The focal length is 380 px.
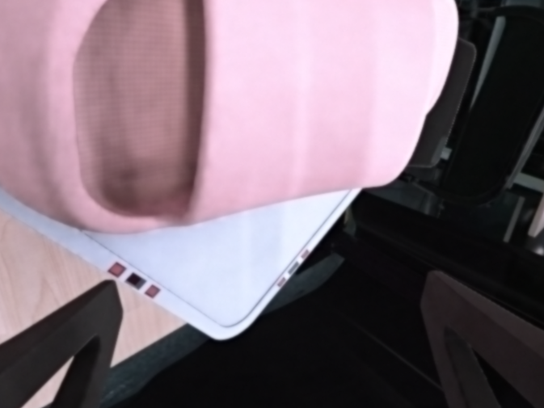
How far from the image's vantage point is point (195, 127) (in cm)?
14.7

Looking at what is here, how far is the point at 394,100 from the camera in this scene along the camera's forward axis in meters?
0.121

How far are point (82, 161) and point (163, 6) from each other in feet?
0.184

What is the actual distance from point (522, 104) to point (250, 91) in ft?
2.744

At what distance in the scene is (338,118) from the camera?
11.9 cm

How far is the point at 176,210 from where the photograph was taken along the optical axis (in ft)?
0.431

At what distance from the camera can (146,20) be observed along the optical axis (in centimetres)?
11.7

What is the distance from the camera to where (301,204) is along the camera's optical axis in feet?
0.793

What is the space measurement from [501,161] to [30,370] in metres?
0.891

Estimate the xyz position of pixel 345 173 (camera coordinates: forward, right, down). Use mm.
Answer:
(133, 26, -11)

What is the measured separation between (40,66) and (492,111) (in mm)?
912

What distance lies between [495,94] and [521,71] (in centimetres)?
6.5

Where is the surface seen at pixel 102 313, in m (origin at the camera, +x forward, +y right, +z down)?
(0.103, -0.045, 0.029)

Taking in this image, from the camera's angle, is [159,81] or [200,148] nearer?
[200,148]

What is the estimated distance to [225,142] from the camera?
0.350 ft

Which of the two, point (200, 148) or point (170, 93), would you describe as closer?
point (200, 148)

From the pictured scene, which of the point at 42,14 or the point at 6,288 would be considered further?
the point at 6,288

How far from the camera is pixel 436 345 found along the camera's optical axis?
4.09 inches

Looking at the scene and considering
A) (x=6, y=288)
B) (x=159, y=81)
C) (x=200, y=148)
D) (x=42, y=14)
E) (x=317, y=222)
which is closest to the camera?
(x=42, y=14)

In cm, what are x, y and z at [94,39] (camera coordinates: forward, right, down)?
(10.9, -5.2, -4.8)

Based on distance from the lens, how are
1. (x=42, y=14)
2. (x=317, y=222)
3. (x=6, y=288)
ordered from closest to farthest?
1. (x=42, y=14)
2. (x=317, y=222)
3. (x=6, y=288)

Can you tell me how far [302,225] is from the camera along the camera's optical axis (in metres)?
0.252
